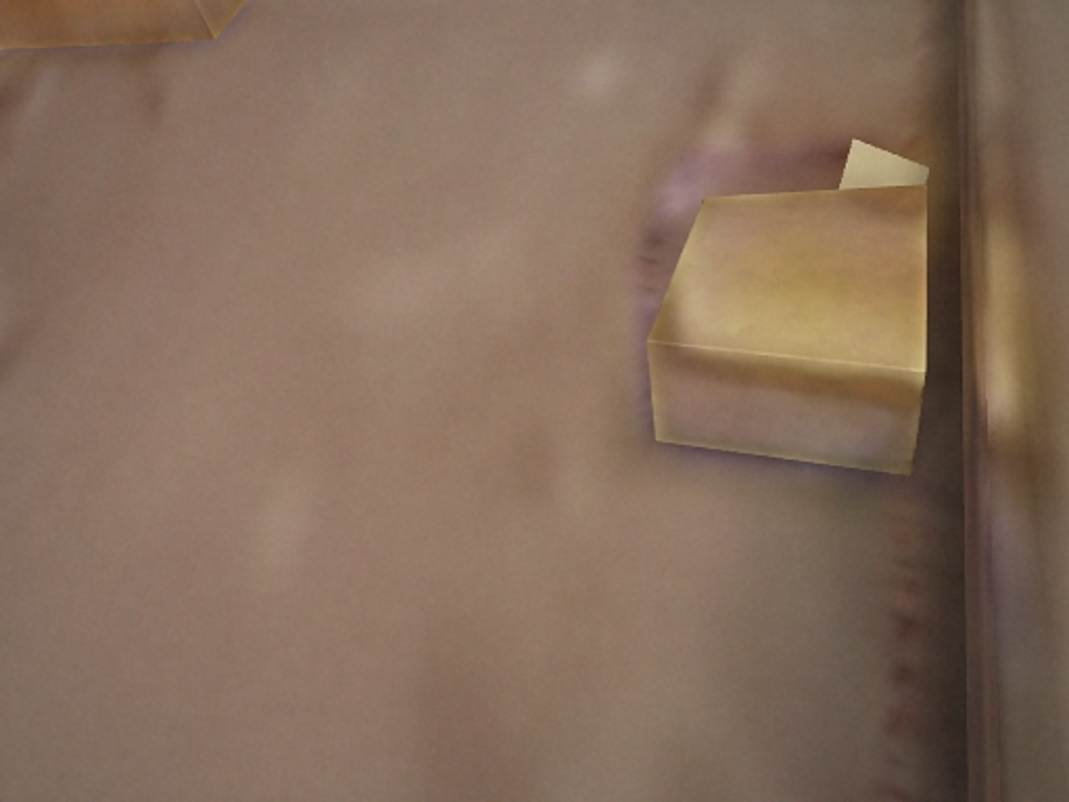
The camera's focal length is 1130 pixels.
The true width of the small yellow scrap @ 792,358 is 0.044 m.
